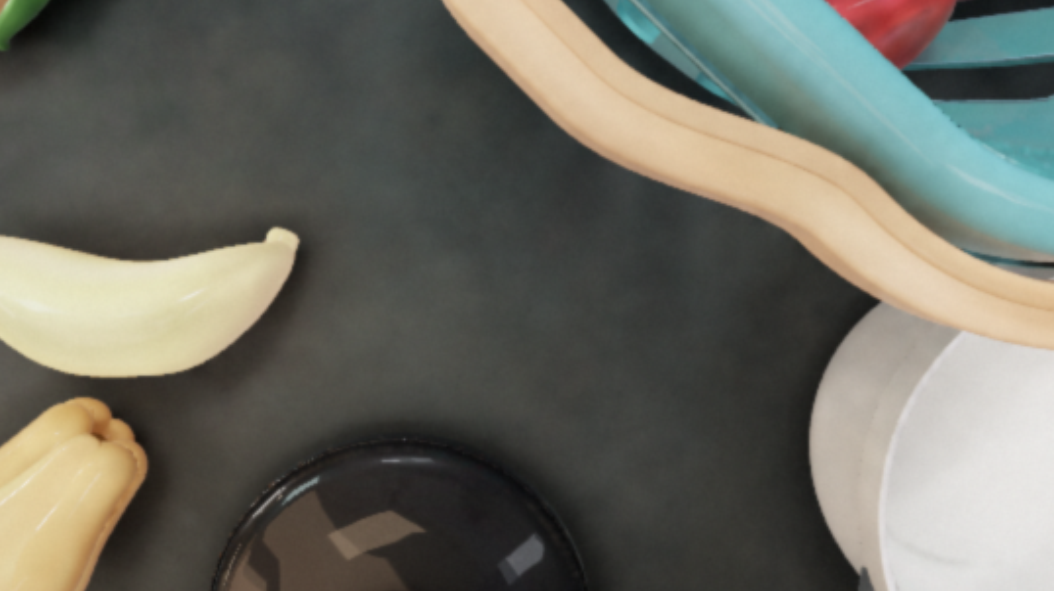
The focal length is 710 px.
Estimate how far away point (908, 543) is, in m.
0.21
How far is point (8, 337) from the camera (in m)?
0.18
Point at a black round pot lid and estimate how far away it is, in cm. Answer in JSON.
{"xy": [465, 554], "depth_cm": 20.1}
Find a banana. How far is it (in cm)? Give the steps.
Position in the image: (98, 298)
Edge pixels: (126, 260), (129, 375)
Size in pixels = sqrt((129 - 126)^2 + (375 - 260)^2) = 115 px
Real size: about 3.1 cm
Distance = focal length * real size / size in pixels = 710 * 3.1 / 115 = 19.1 cm
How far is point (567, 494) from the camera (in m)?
0.22
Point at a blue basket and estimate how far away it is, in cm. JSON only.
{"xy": [723, 12], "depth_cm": 8.9}
